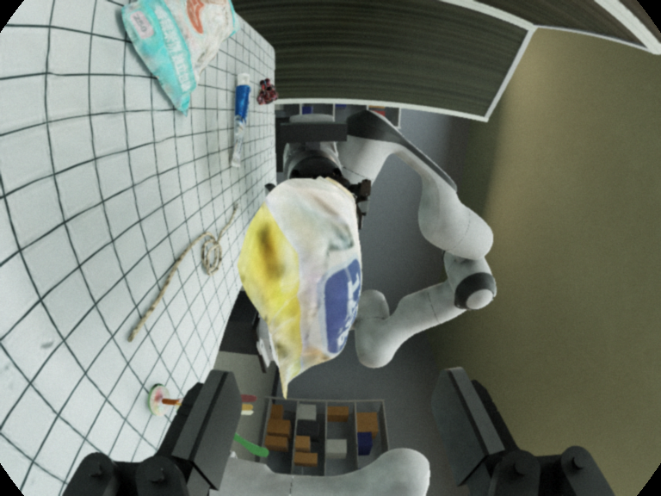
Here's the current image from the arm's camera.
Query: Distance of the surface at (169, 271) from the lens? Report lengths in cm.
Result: about 30.3 centimeters
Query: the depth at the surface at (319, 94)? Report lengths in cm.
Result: about 112.7 centimeters
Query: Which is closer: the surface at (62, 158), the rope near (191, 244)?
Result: the surface at (62, 158)
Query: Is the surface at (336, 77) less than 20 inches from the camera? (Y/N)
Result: N
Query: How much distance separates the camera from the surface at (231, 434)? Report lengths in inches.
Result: about 2.8 inches
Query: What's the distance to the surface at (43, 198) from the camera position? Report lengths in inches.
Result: about 4.4 inches
